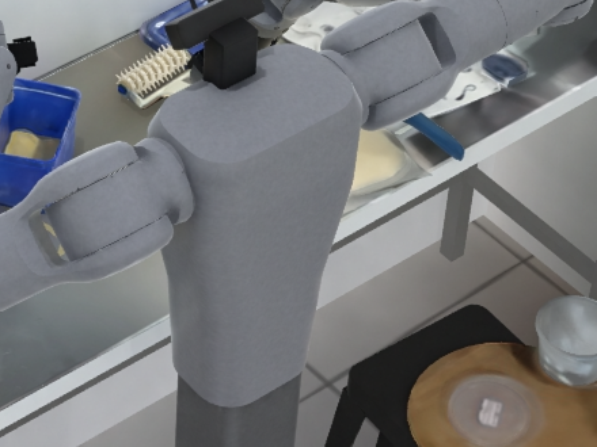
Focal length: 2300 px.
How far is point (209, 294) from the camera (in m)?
2.506
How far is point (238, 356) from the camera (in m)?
2.585
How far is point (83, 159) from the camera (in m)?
2.351
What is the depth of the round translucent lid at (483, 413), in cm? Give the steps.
Physical size: about 11.7 cm
Edge pixels: (447, 413), (530, 413)
Size in the image = 530 - 447 = 83 px
Depth = focal length * physical size / size in the image = 2300 * 11.7 / 83 = 324.2 cm
